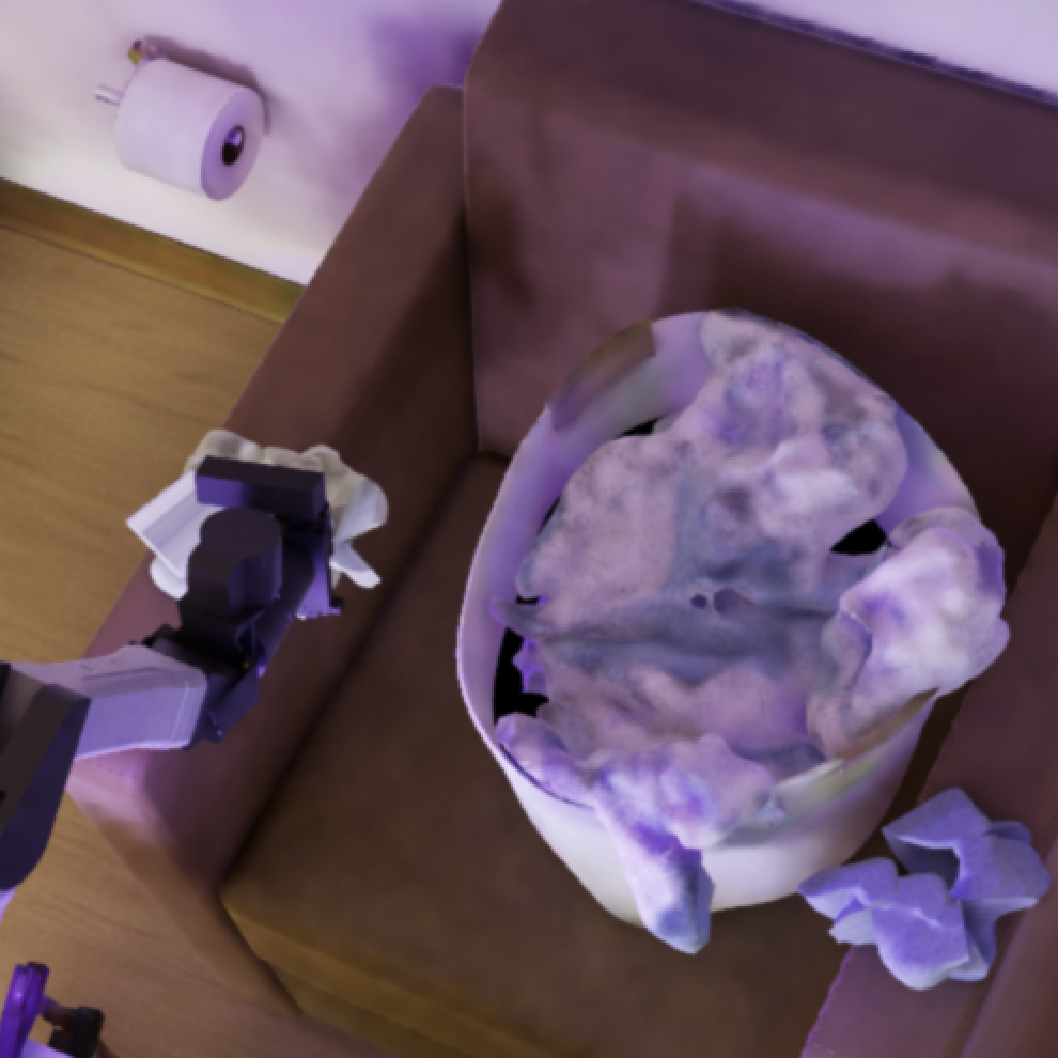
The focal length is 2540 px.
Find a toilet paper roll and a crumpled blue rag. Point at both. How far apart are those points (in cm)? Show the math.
Toilet paper roll: pixel (189, 142), depth ≈ 249.2 cm
Crumpled blue rag: pixel (922, 926), depth ≈ 174.9 cm
Difference across the image ≈ 88.5 cm
Depth difference = 249.2 - 174.9 = 74.3 cm
Total distance = √(difference across the image² + depth difference²) = √(88.5² + 74.3²) = 115.6 cm
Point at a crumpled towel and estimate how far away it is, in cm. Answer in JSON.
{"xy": [652, 670], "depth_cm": 189.3}
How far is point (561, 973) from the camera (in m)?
2.107
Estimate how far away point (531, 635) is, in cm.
191.4
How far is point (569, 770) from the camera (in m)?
1.792
